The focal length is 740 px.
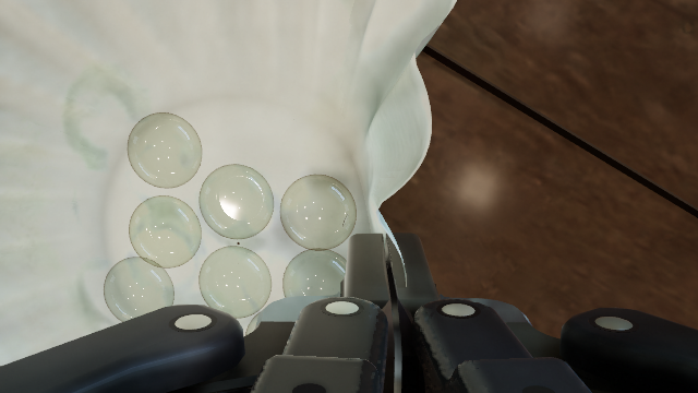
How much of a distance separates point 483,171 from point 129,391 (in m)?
0.175

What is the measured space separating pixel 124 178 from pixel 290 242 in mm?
45

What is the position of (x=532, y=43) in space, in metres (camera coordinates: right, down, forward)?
(0.057, -0.047, 0.227)

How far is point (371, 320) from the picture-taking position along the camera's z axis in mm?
92

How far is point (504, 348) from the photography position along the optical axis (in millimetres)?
84

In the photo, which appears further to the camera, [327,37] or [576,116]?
[576,116]

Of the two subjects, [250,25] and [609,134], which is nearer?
[250,25]

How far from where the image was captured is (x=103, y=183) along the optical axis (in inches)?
7.25

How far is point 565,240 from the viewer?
23.7 centimetres

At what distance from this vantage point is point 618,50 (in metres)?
0.222

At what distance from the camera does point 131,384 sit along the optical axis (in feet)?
0.262

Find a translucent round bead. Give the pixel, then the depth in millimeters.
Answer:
(165,237), 174 millimeters

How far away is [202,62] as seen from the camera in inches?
6.59

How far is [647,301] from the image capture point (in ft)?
0.774

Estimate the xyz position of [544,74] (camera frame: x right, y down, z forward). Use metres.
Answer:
(0.061, -0.038, 0.228)

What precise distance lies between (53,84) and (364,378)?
0.120m

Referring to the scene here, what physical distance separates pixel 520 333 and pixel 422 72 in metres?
0.147

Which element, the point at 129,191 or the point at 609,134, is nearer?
the point at 129,191
